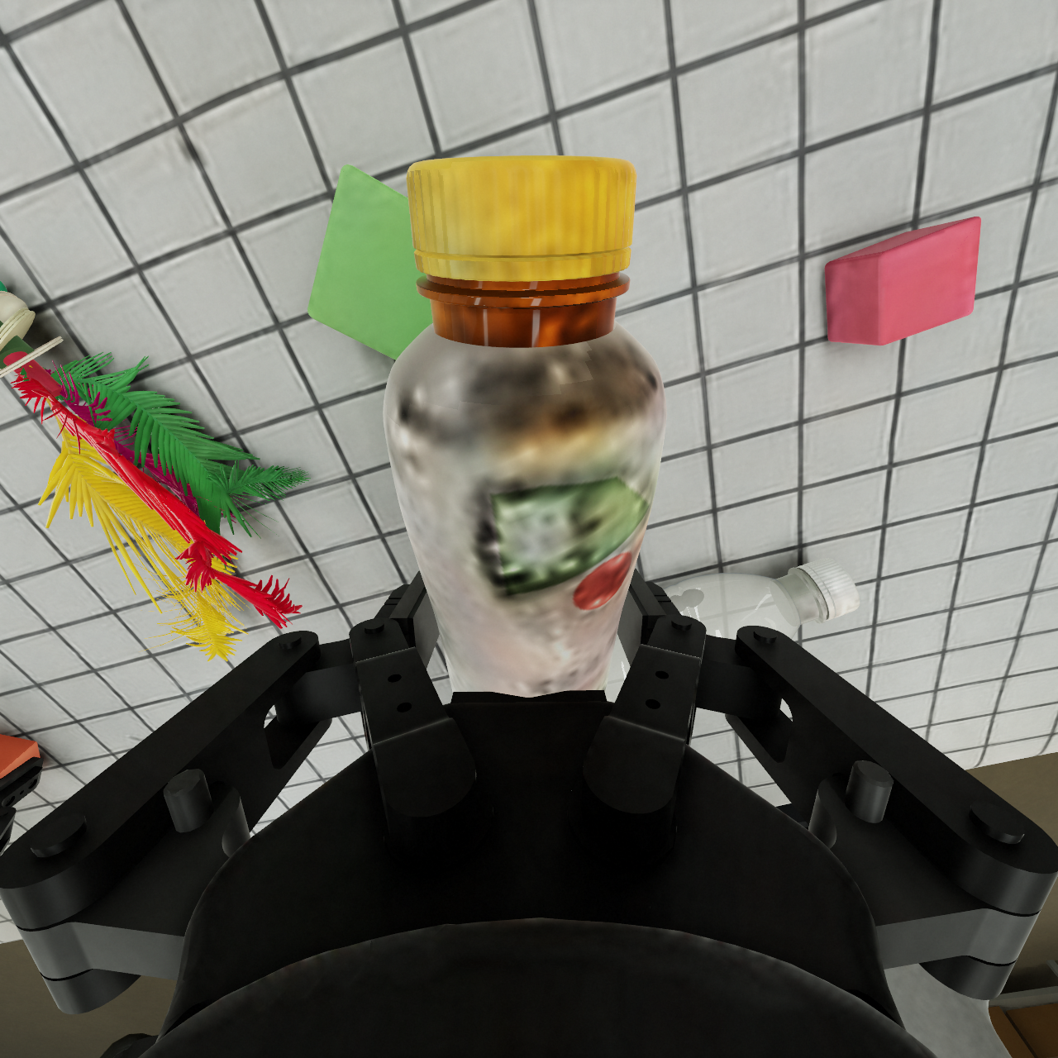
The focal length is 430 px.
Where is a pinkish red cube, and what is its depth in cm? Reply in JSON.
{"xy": [888, 310], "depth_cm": 16.8}
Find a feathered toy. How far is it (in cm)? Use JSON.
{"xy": [169, 519], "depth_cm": 20.7}
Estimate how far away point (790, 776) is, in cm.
8.7
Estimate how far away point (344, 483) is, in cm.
23.6
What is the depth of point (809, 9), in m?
0.156
